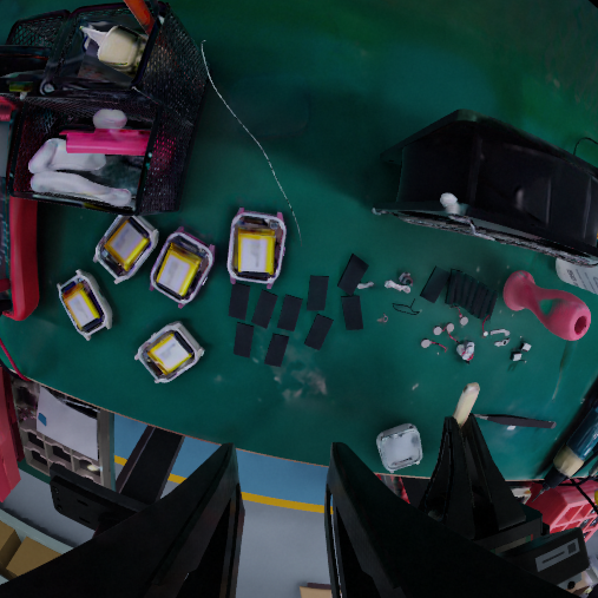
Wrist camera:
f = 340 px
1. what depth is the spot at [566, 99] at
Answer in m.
0.193 m.
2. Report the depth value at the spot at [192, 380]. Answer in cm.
25.5 cm.
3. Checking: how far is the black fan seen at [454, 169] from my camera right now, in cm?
12.5 cm.
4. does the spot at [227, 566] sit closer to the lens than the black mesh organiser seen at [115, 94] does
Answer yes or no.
Yes.
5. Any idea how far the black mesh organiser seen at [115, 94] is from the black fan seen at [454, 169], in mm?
158 mm.
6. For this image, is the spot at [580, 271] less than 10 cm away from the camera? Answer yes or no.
No.
